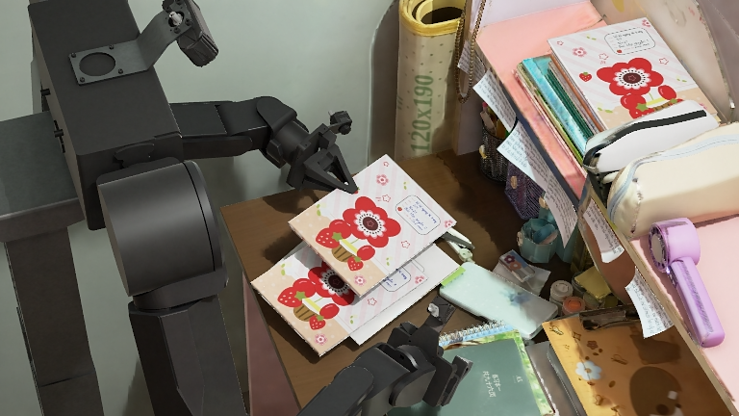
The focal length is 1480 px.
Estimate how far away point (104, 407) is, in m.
2.866
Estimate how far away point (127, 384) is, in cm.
284.0
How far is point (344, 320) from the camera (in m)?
2.163
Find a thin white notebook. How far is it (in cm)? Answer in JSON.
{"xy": [428, 257], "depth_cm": 225.2}
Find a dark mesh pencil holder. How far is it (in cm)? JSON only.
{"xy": [484, 170], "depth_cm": 243.0}
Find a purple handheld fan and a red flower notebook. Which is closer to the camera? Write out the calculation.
Purple handheld fan: at (675, 256), depth ≈ 182.2 cm
Red flower notebook: at (386, 204), depth ≈ 224.4 cm
Compare the depths: 182.2 < 224.4
Closer to the camera: purple handheld fan
